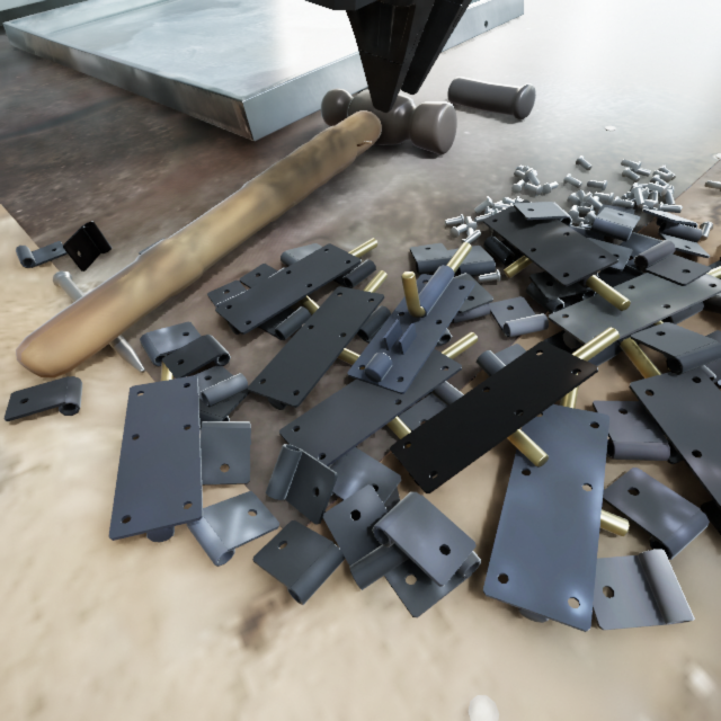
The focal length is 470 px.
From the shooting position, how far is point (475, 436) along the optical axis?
162 mm

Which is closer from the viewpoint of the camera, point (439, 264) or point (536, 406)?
point (536, 406)

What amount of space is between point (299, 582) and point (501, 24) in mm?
633

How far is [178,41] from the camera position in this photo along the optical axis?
2.036 feet

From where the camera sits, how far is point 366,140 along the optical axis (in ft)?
1.089

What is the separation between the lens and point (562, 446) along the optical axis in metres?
0.162

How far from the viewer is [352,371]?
201 mm

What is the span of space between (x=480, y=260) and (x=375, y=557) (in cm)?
16.4

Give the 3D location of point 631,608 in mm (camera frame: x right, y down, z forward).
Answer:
(79, 73, 136)

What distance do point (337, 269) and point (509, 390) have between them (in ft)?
0.372

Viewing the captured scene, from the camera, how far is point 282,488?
168mm

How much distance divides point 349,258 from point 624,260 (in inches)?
5.47

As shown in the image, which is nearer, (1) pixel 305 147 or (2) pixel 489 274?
(2) pixel 489 274

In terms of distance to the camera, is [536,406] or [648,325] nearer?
[536,406]

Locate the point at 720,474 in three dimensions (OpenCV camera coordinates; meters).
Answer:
(0.117, 0.037, 0.152)

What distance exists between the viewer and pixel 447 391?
0.190 metres

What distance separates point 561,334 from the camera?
215mm
